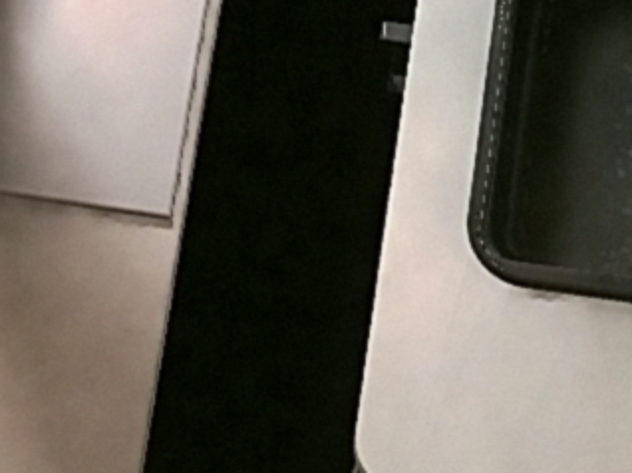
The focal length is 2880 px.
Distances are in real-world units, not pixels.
1. How far is the spot at (205, 442) located from the spot at (281, 384)? Reply in plain English.
Straight-line distance, the spot at (205, 442) to the spot at (281, 384): 0.07m.
2. How far is the spot at (603, 58) located from the spot at (575, 297)? Reply in plain English.
Straight-line distance, the spot at (603, 58) to the spot at (575, 297): 0.17m.
3. How far is the spot at (88, 58) located from the spot at (334, 243)? Reply in plain English.
Straight-line distance, the spot at (88, 58) to the spot at (334, 243): 0.47m.
4. Determine whether the spot at (603, 58) is positioned farther from the camera than the spot at (281, 384).
nope
5. How far away does the spot at (334, 243) sit from the point where this was shot? Reply in plain English.
Relative to the camera, the spot at (334, 243) sits at a depth of 2.03m.
6. What's the camera's distance to the spot at (58, 2)? Reply in plain English.
The distance between the lens and the spot at (58, 2) is 1.60m.
7. Find which of the spot at (205, 442) and the spot at (575, 297) lies farther from the camera. Reply in plain English.
Of the spot at (205, 442) and the spot at (575, 297), the one farther from the camera is the spot at (205, 442).
8. the depth at the spot at (88, 58)? Reply in plain English.
The spot at (88, 58) appears at a camera distance of 1.59m.
